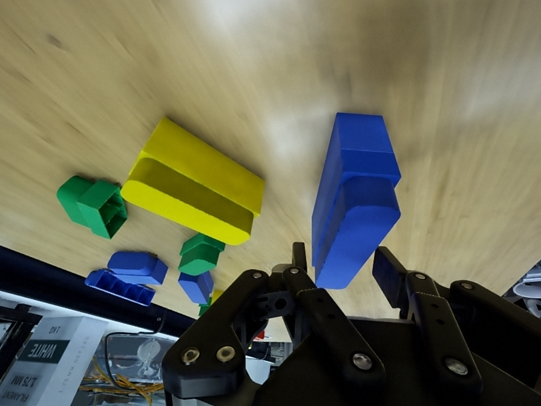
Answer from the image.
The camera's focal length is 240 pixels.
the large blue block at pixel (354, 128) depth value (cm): 15
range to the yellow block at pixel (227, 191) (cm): 19
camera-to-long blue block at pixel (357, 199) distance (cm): 12
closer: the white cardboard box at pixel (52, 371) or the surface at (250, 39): surface at (250, 39)
